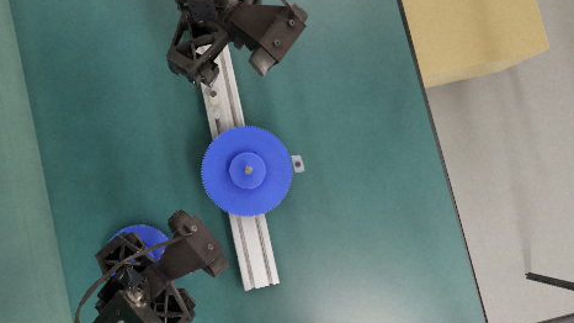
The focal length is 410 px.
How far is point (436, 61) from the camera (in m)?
1.290
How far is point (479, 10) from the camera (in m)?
1.309
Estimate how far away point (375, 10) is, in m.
0.768
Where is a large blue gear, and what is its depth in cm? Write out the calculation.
Pixel: (272, 162)
Opposite edges: (207, 151), (286, 191)
Span in the image = sqrt((286 - 207)^2 + (191 - 151)^2) = 89 px
Actual span: about 14.8 cm
Distance = focal length * actual span / span in the image = 410 * 14.8 / 89 = 68.2 cm
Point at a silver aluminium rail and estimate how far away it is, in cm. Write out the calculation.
Pixel: (255, 231)
Opposite edges: (236, 251), (270, 244)
Span in the image = sqrt((270 - 236)^2 + (251 - 244)^2) = 35 px
Actual span: about 5.9 cm
Distance = focal length * actual span / span in the image = 410 * 5.9 / 35 = 69.1 cm
